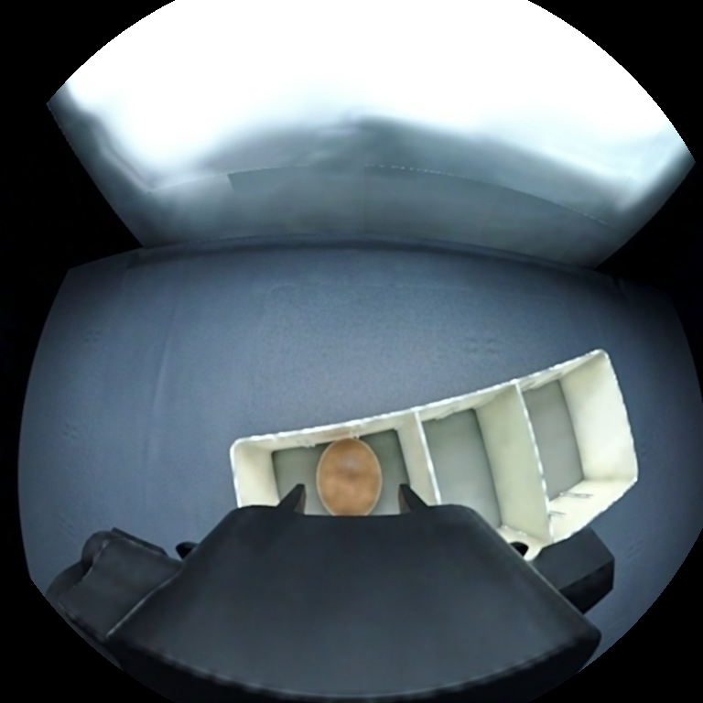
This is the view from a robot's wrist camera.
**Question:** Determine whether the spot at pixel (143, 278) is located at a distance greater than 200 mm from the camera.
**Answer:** Yes

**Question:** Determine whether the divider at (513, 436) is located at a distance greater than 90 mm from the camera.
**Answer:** Yes

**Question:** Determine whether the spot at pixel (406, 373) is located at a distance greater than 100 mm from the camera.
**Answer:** Yes

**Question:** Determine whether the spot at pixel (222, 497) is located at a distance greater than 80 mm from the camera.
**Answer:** Yes

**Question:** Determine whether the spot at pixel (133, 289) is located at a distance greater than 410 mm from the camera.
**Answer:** No

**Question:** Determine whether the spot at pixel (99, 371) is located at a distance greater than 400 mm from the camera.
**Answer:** No

